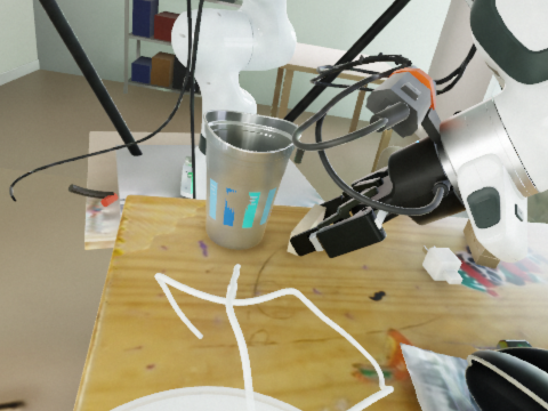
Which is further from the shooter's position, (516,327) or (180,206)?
(180,206)

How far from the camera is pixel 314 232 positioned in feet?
1.380

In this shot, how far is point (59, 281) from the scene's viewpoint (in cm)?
172.9

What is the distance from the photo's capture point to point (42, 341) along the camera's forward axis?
1.465 metres

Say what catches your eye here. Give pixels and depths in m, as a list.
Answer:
- charger (443,268): 0.451 m
- silver cup (267,146): 0.455 m
- wooden block (467,232): 0.550 m

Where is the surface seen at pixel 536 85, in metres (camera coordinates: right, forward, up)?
(0.194, 0.313, 0.089)

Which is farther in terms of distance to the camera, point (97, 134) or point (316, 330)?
point (97, 134)

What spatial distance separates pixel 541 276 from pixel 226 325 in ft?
1.272

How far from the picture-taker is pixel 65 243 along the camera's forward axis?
1943mm

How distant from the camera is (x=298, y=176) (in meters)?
1.152

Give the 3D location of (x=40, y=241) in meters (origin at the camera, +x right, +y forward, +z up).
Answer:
(-1.045, 1.928, -0.161)

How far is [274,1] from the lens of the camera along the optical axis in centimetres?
72.1

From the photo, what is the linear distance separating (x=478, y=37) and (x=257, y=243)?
0.278 m

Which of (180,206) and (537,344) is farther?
(180,206)

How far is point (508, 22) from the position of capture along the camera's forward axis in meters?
0.314

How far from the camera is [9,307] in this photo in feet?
5.154

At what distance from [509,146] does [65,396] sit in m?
1.418

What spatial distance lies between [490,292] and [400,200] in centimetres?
17.8
